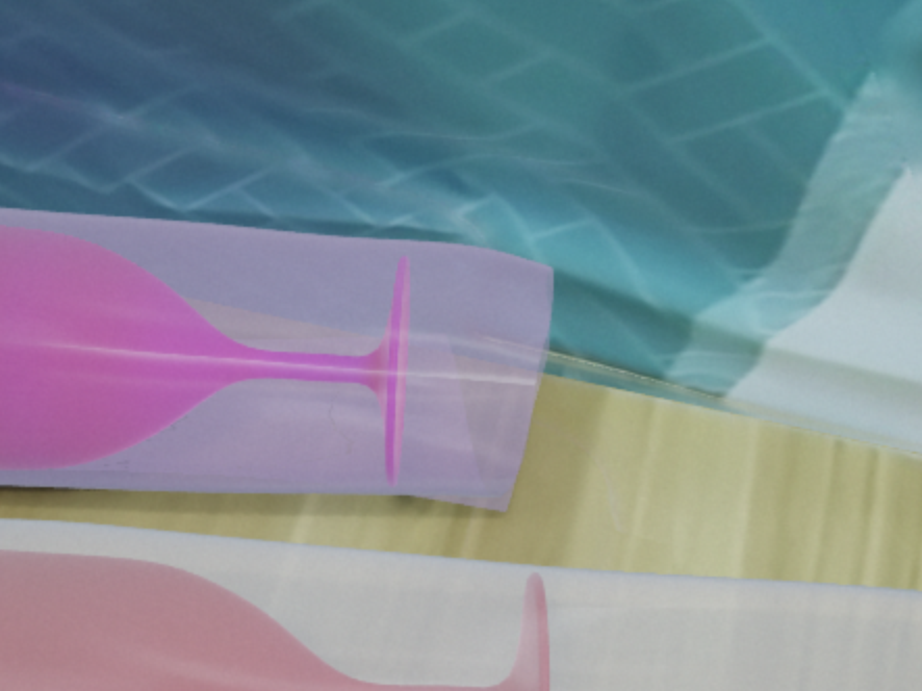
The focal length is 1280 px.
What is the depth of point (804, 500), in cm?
44.7
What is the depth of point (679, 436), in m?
0.458
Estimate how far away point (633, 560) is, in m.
0.435
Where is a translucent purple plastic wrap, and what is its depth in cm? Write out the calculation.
Location: (207, 309)
Edge pixels: (160, 490), (182, 220)
Size in pixels = sqrt((182 - 160)^2 + (490 - 220)^2) = 271 px
True size: about 8.6 cm
Distance from the camera = focal length * true size / size in pixels = 1280 * 8.6 / 271 = 40.6 cm
